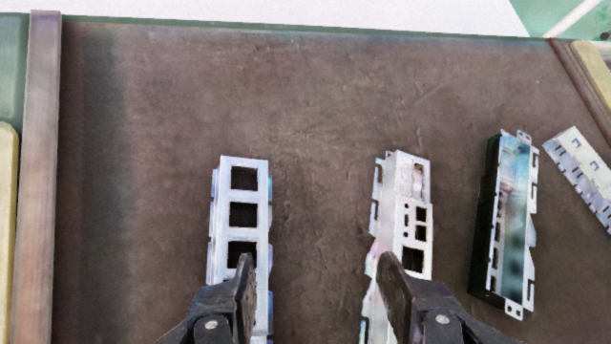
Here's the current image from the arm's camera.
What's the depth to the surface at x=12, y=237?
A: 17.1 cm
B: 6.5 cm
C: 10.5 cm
A: 17.1 cm
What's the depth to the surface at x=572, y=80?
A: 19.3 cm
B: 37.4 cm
B: 37.4 cm
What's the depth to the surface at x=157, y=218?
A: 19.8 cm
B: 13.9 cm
A: 19.8 cm
